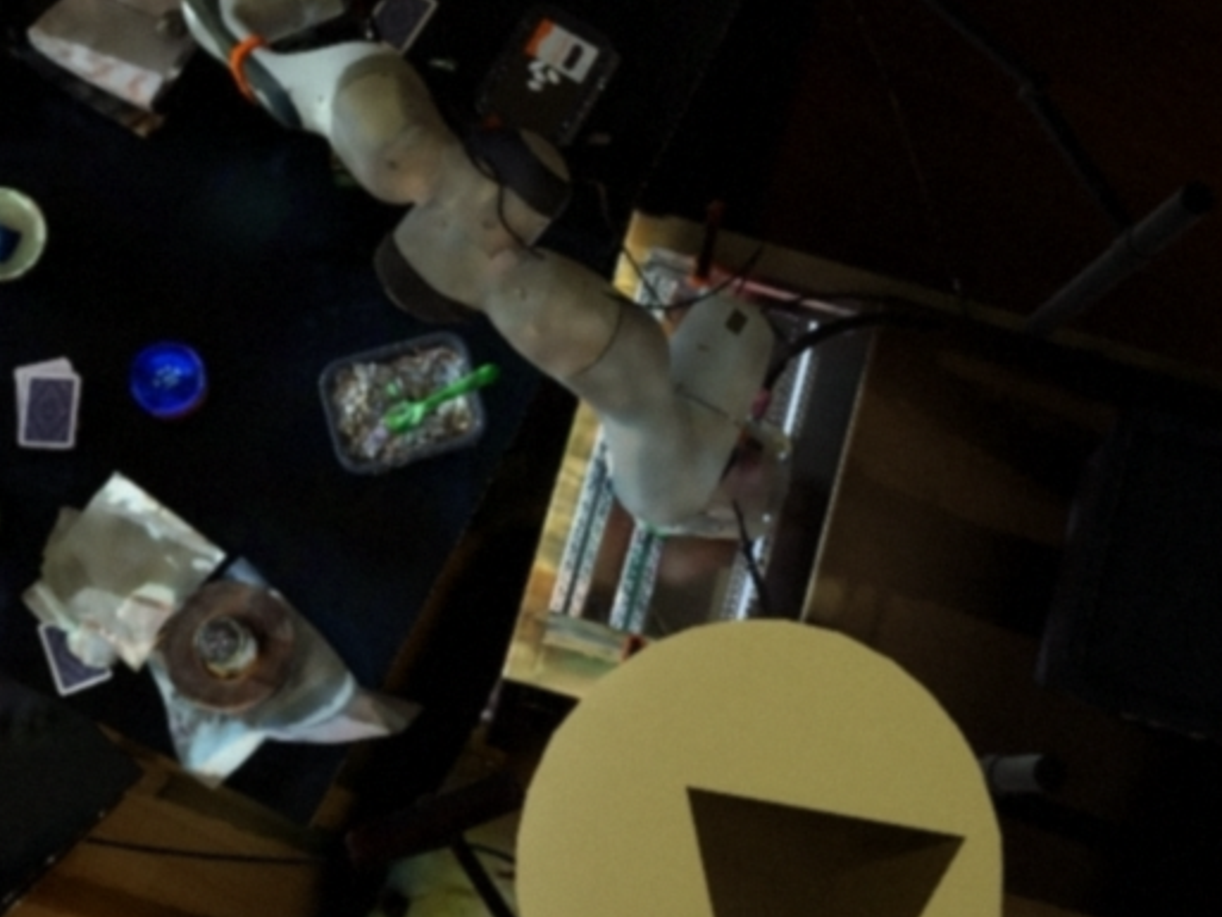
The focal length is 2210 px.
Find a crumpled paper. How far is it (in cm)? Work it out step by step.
Pixel: (148, 587)
Endpoints: (85, 622), (170, 512)
Apparent size = √((170 - 85)² + (622 - 512)²) = 139 px
Physical size ≈ 16.2 cm
Depth = focal length · physical size / apparent size = 2210 · 16.2 / 139 = 257.6 cm
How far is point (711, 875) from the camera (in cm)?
97.3
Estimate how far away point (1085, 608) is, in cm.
245.3
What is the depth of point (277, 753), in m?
2.629
